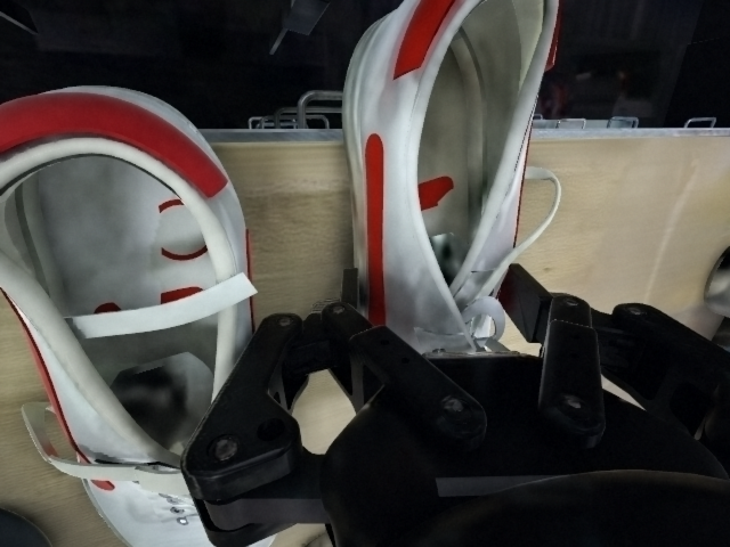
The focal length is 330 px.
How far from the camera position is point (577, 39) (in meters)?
1.159

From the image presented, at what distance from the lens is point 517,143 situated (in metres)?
0.114

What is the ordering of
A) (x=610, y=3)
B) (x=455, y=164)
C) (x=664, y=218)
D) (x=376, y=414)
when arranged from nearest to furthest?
(x=376, y=414) < (x=455, y=164) < (x=664, y=218) < (x=610, y=3)

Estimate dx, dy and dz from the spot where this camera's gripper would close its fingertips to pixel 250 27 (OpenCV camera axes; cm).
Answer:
(-31.7, -61.2, 63.8)

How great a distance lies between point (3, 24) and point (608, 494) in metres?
1.116

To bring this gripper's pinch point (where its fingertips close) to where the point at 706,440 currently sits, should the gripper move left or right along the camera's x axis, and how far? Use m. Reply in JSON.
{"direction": "right", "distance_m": 0.047}

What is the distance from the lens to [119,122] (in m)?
0.063

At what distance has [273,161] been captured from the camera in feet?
0.471

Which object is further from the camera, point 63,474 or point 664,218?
point 664,218

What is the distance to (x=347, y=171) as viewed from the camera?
0.157m

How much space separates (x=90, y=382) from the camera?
9.3 centimetres

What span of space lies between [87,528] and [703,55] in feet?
7.102

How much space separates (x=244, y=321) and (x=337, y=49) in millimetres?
1011

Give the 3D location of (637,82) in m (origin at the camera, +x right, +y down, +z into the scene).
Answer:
(1.116, -0.784, 1.333)

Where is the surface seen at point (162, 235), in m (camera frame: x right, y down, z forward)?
(-0.076, -0.014, 0.121)

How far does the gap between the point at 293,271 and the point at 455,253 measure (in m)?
0.080

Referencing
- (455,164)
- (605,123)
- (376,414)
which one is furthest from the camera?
(605,123)

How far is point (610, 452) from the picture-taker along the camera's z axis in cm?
6.6

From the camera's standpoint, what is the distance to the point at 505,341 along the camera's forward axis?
0.250m

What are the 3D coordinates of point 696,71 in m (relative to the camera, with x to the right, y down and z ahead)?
(1.374, -0.839, 1.348)

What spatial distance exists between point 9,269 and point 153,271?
52mm

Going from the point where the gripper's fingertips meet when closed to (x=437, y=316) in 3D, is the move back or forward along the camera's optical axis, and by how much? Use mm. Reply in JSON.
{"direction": "back", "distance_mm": 59}

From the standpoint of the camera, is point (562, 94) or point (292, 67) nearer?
point (292, 67)

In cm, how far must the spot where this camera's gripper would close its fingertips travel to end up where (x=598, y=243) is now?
16.8

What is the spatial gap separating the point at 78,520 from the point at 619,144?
392mm

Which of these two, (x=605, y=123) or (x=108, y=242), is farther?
(x=605, y=123)

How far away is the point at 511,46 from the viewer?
0.388ft
